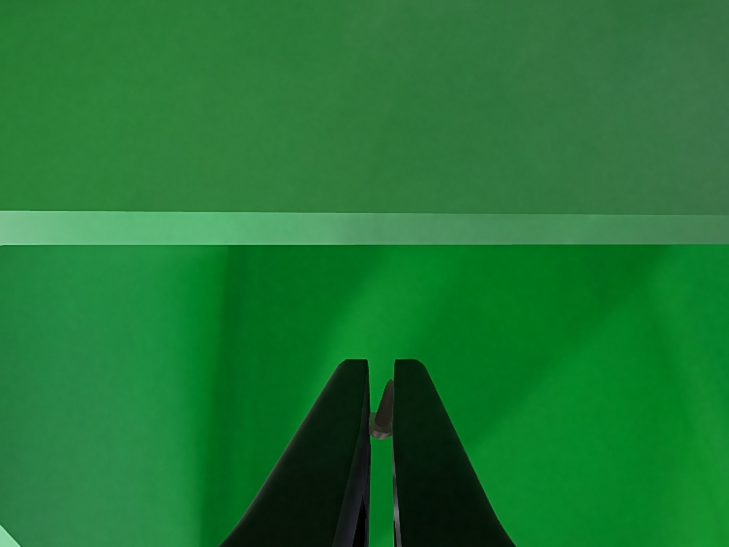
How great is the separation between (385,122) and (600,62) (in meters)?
0.019

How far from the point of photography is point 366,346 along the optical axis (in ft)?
0.890

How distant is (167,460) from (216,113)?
0.439 feet

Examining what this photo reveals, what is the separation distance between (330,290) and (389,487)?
75 millimetres

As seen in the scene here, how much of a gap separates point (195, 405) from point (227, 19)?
163 millimetres

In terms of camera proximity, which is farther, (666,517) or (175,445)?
(666,517)

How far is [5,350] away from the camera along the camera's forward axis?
82 millimetres

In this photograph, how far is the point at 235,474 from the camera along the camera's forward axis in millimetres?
241

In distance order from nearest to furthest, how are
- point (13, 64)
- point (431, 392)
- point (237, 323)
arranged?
1. point (13, 64)
2. point (431, 392)
3. point (237, 323)

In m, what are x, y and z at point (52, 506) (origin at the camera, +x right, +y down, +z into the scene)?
(-0.038, 0.028, 0.097)

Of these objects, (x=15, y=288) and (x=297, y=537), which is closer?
(x=297, y=537)

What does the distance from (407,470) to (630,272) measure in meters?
0.256

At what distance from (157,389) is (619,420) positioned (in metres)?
0.170

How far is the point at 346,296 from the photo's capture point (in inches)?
11.10

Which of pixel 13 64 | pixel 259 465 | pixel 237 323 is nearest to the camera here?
pixel 13 64

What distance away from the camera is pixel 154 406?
15.6 cm

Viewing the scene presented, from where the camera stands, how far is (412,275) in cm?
29.0

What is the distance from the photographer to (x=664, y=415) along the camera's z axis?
26.7 centimetres

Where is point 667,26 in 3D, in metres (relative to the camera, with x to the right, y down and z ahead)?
(0.025, -0.021, 0.063)

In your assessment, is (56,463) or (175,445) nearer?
(56,463)

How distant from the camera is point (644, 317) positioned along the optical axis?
0.950ft

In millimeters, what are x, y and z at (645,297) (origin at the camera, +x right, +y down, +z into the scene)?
(109, 9, 295)

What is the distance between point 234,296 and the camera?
0.894ft
